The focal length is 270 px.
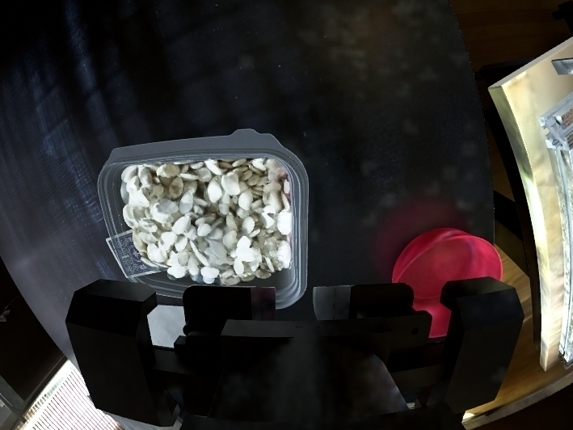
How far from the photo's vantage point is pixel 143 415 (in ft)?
0.25

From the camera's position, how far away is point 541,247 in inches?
10.05

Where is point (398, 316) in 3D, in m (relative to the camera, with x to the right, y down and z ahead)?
(0.039, 0.035, 0.086)

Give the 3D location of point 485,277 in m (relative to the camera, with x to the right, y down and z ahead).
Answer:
(0.090, 0.028, 0.099)

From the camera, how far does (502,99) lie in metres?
0.20

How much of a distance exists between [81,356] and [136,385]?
2.5 centimetres

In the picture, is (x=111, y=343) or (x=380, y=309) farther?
(x=380, y=309)

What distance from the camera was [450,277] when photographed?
260 millimetres

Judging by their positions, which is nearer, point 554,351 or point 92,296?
point 92,296

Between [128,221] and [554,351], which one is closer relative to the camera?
[128,221]

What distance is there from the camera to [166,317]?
0.34 m

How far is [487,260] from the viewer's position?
22.2 cm

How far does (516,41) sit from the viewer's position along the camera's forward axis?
0.65m

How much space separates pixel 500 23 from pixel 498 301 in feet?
4.00

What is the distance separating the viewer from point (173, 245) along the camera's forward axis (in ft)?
0.77

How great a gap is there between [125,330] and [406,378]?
9.9 centimetres

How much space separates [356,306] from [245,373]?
0.196ft
